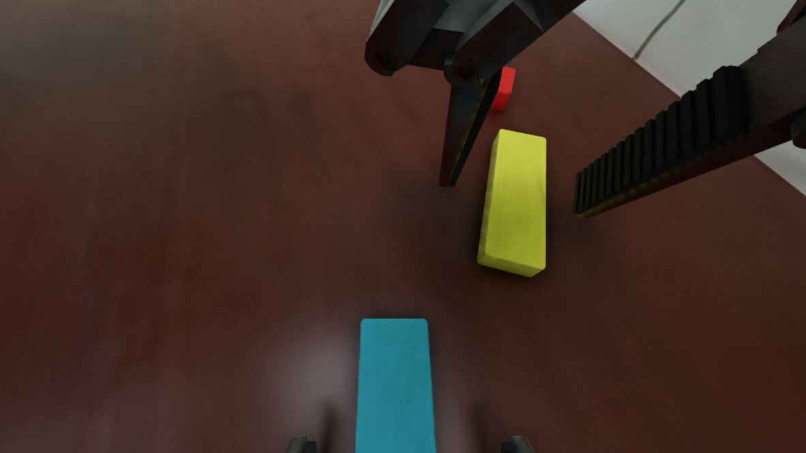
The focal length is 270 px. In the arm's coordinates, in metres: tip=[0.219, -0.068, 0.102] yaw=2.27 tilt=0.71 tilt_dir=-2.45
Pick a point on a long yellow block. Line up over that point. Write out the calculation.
Long yellow block: at (510, 230)
Going straight down, the gripper lands at: (404, 443)
Error right in the image ≈ 0.057 m
Error up in the image ≈ 0.084 m
Image right, in the arm's axes = (cos(yaw), sin(yaw)) = (cos(2.27), sin(2.27)) = (-0.644, 0.765)
Image up, in the arm's axes = (-sin(yaw), cos(yaw)) = (-0.765, -0.644)
Move = error right · image right + error up · image up = 0.057 · (-0.644, 0.765) + 0.084 · (-0.765, -0.644) = (-0.101, -0.010) m
Goal = tip + move = (0.219, -0.068) + (-0.101, -0.010) = (0.118, -0.078) m
Distance to move = √((-0.101)² + (-0.010)²) = 0.101 m
Already lined up (within 0.02 m)? 0.101 ≥ 0.02, so no
